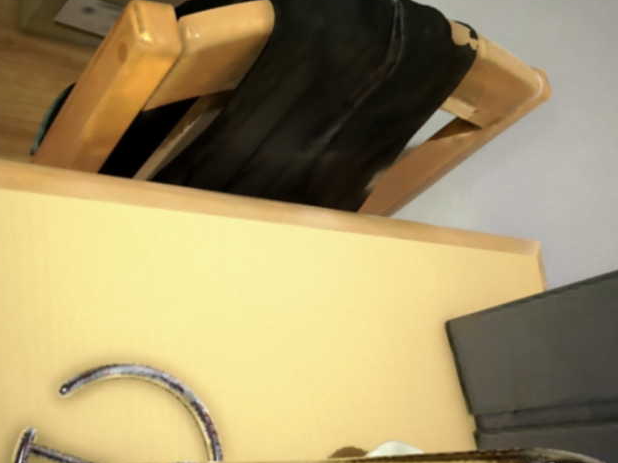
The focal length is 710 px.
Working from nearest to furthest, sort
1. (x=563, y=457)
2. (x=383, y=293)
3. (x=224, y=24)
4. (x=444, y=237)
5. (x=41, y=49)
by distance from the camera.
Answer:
(x=563, y=457)
(x=224, y=24)
(x=383, y=293)
(x=444, y=237)
(x=41, y=49)

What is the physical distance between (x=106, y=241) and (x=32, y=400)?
11.1 centimetres

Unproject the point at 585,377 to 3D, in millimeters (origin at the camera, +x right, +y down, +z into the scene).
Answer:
(213, 113, 546)

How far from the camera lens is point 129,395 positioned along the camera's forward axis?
1.454 feet

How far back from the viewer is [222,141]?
561mm

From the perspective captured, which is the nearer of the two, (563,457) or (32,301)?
(563,457)

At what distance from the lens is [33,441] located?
0.391 meters

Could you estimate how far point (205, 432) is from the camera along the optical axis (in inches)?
18.12

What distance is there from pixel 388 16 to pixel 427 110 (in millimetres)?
139

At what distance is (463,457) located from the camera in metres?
0.213

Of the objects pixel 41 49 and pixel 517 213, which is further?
pixel 41 49

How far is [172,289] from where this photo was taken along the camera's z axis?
48.4 centimetres

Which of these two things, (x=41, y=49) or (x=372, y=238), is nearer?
(x=372, y=238)

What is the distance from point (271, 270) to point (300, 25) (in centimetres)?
18.3

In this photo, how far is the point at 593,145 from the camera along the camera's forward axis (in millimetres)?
769

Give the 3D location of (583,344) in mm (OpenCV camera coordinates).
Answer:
(212, 87, 545)

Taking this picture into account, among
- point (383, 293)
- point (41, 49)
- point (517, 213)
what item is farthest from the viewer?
point (41, 49)

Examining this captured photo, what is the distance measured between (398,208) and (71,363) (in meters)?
0.522

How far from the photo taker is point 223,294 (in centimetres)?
50.9

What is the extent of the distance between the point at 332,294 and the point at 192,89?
7.86 inches

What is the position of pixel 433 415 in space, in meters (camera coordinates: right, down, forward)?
(0.108, 0.159, 0.611)

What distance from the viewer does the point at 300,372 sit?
1.749ft

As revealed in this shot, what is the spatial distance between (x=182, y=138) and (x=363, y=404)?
0.264 m
